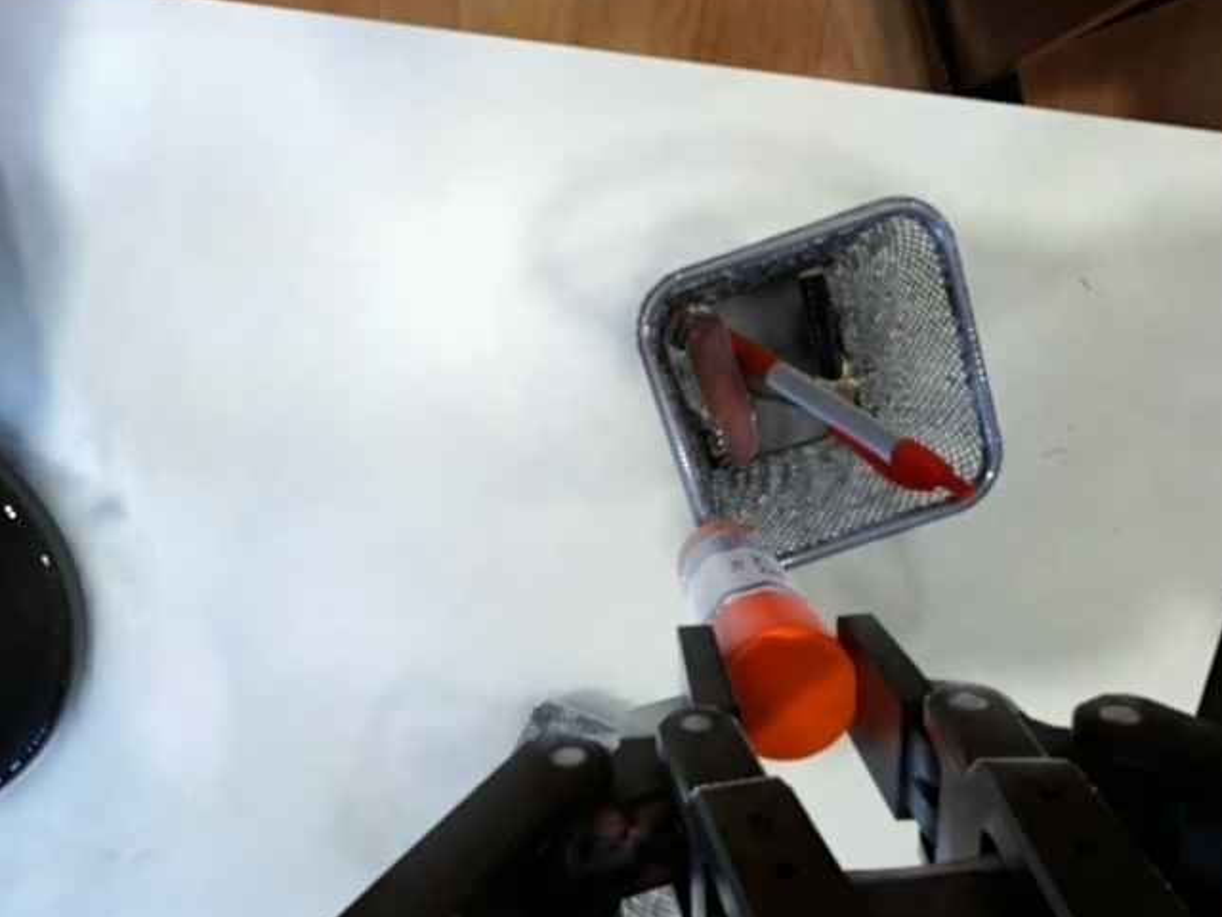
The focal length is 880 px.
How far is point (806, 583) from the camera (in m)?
0.401
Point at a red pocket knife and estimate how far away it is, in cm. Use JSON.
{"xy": [728, 430], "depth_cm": 34.1}
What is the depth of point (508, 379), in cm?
37.0
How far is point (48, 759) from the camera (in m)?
0.411
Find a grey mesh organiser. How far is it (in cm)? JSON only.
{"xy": [770, 302], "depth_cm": 36.3}
